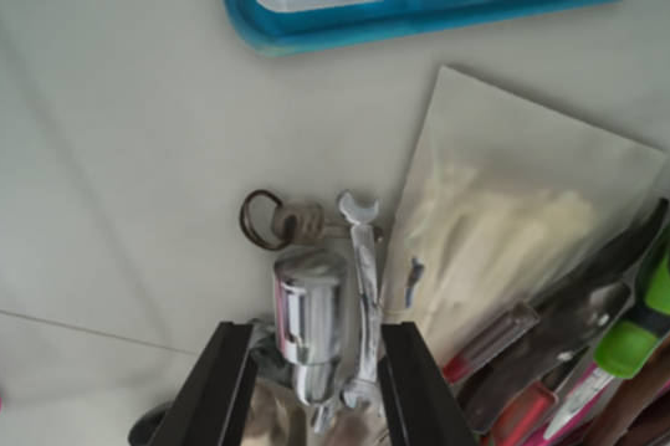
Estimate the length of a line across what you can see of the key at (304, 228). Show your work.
Real size ~ 4.8 cm
Edge pixels: (239, 214), (349, 239)
Size in the image = sqrt((349 - 239)**2 + (239 - 214)**2) = 113 px
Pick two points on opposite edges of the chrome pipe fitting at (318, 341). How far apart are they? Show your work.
Real size ~ 3.1 cm
Edge pixels: (276, 341), (348, 341)
Size in the image = 348 - 276 = 72 px
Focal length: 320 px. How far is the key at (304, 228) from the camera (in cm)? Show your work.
Depth = focal length * real size / size in the image = 320 * 4.8 / 113 = 13.6 cm
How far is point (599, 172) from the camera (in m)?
0.13
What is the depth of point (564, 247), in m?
0.14
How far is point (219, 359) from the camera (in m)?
0.10
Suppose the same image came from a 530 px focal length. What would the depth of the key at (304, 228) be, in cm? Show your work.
Depth = focal length * real size / size in the image = 530 * 4.8 / 113 = 22.5 cm
